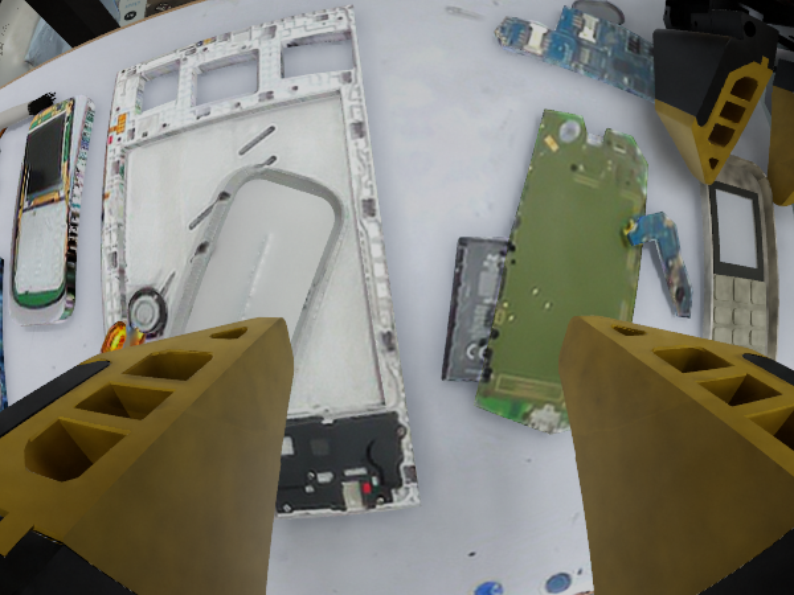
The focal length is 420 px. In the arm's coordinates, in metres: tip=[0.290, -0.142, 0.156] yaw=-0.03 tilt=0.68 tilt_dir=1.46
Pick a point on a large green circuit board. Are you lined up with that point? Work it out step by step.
Large green circuit board: pixel (549, 282)
Going straight down, the gripper lands at: (404, 330)
Gap right in the image ≈ 0.053 m
Gap up in the image ≈ 0.017 m
Image right, in the arm's axes = (cos(yaw), sin(yaw)) = (cos(-0.03), sin(-0.03)) = (1.000, -0.030)
Image up, in the arm's axes = (-sin(yaw), cos(yaw)) = (0.030, 1.000)
Move = gap right * image right + gap up * image up = 0.053 * (1.000, -0.030) + 0.017 * (0.030, 1.000) = (0.054, 0.015) m
New position = tip + move = (0.290, -0.142) + (0.054, 0.015) = (0.344, -0.127) m
Distance to move = sqrt(0.054^2 + 0.015^2) = 0.056 m
Lined up (within 0.02 m)? 0.056 >= 0.02, so no
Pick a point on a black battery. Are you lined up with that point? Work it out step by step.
Black battery: pixel (471, 283)
Going straight down, the gripper lands at: (404, 330)
Gap right in the image ≈ 0.024 m
Gap up in the image ≈ 0.017 m
Image right, in the arm's axes = (cos(yaw), sin(yaw)) = (cos(-0.03), sin(-0.03)) = (1.000, -0.030)
Image up, in the arm's axes = (-sin(yaw), cos(yaw)) = (0.030, 1.000)
Move = gap right * image right + gap up * image up = 0.024 * (1.000, -0.030) + 0.017 * (0.030, 1.000) = (0.025, 0.016) m
New position = tip + move = (0.290, -0.142) + (0.025, 0.016) = (0.315, -0.126) m
Distance to move = sqrt(0.025^2 + 0.016^2) = 0.030 m
Lined up (within 0.02 m)? 0.030 >= 0.02, so no
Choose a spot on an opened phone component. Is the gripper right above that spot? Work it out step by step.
Opened phone component: pixel (60, 209)
Going straight down, the gripper lands at: (404, 330)
Gap right in the image ≈ -0.163 m
Gap up in the image ≈ 0.052 m
Image right, in the arm's axes = (cos(yaw), sin(yaw)) = (cos(-0.03), sin(-0.03)) = (1.000, -0.030)
Image up, in the arm's axes = (-sin(yaw), cos(yaw)) = (0.030, 1.000)
Move = gap right * image right + gap up * image up = -0.163 * (1.000, -0.030) + 0.052 * (0.030, 1.000) = (-0.161, 0.057) m
New position = tip + move = (0.290, -0.142) + (-0.161, 0.057) = (0.129, -0.085) m
Distance to move = sqrt((-0.161)^2 + 0.057^2) = 0.171 m
Lined up (within 0.02 m)? 0.171 >= 0.02, so no
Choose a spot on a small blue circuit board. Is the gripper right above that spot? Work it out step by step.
Small blue circuit board: pixel (676, 273)
Going straight down, the gripper lands at: (404, 330)
Gap right in the image ≈ 0.112 m
Gap up in the image ≈ 0.020 m
Image right, in the arm's axes = (cos(yaw), sin(yaw)) = (cos(-0.03), sin(-0.03)) = (1.000, -0.030)
Image up, in the arm's axes = (-sin(yaw), cos(yaw)) = (0.030, 1.000)
Move = gap right * image right + gap up * image up = 0.112 * (1.000, -0.030) + 0.020 * (0.030, 1.000) = (0.113, 0.017) m
New position = tip + move = (0.290, -0.142) + (0.113, 0.017) = (0.403, -0.125) m
Distance to move = sqrt(0.113^2 + 0.017^2) = 0.114 m
Lined up (within 0.02 m)? 0.114 >= 0.02, so no
